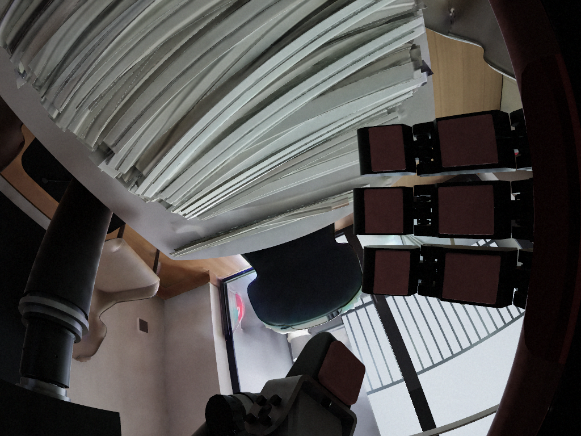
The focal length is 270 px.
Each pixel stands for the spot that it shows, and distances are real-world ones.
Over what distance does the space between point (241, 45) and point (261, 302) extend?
3.368 feet

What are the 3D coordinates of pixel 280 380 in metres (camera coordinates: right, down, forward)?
(-0.004, 0.059, 0.089)

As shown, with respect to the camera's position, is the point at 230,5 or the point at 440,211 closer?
the point at 440,211

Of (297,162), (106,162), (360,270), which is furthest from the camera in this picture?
(360,270)

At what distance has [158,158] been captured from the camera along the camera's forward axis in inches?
14.01

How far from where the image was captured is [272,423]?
6.8 centimetres

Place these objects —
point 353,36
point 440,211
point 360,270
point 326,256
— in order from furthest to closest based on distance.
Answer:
point 326,256, point 360,270, point 353,36, point 440,211

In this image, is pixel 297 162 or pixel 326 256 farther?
pixel 326 256

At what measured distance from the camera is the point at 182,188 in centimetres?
44.0

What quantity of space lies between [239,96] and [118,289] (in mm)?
1388

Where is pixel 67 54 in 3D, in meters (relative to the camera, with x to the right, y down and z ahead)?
(-0.267, -0.195, 0.210)

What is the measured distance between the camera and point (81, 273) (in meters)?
0.477

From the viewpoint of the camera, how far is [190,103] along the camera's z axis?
0.318 meters

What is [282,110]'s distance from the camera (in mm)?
384

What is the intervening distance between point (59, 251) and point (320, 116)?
0.607 metres

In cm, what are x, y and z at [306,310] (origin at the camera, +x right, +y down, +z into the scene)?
(6.4, 37.9, 107.9)

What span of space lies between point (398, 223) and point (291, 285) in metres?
1.047

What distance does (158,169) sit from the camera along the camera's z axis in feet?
1.212

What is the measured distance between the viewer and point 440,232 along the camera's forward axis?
0.406 feet

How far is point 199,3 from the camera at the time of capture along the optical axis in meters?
0.225

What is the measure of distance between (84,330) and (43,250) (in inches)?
7.97

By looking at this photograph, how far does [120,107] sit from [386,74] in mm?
394

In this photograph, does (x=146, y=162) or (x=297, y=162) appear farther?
(x=297, y=162)
